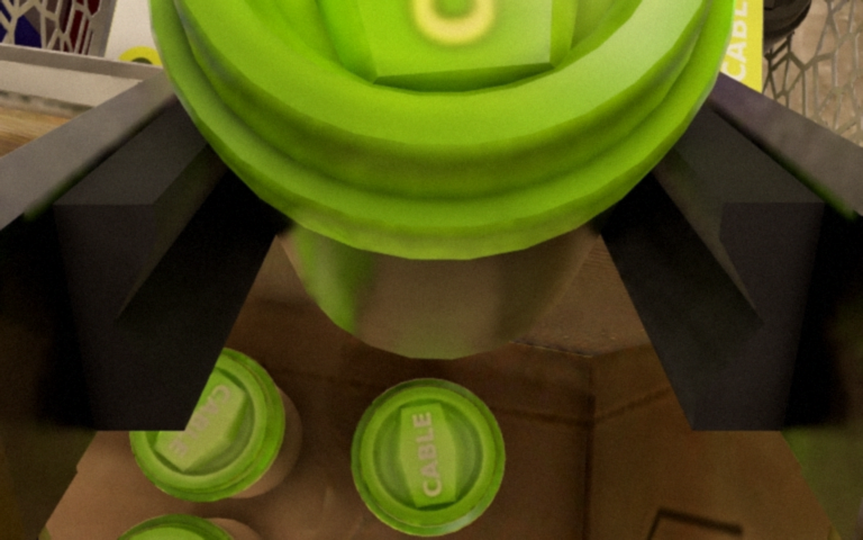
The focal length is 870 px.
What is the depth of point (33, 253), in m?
0.06
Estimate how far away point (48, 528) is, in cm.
34.4
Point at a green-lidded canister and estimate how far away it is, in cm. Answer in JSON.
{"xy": [445, 469], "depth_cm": 28.1}
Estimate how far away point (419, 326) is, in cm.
10.9
